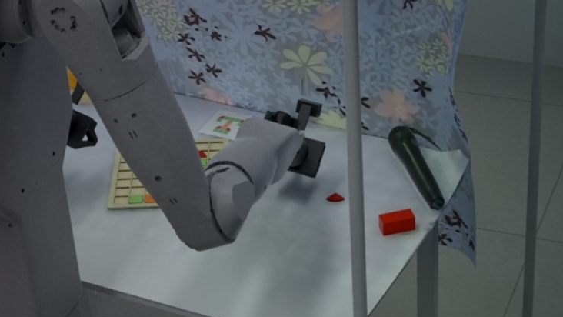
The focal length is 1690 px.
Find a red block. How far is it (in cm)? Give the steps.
Position in the image: (386, 220)
Opposite edges: (379, 225), (415, 218)
Span in pixels = sqrt((415 - 379)**2 + (225 - 218)**2) = 37 px
Actual span ~ 6.7 cm
Depth = focal length * actual span / span in pixels = 1690 * 6.7 / 37 = 306.0 cm
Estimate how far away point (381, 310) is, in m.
4.066
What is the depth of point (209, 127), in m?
3.427
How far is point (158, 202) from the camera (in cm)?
258.6
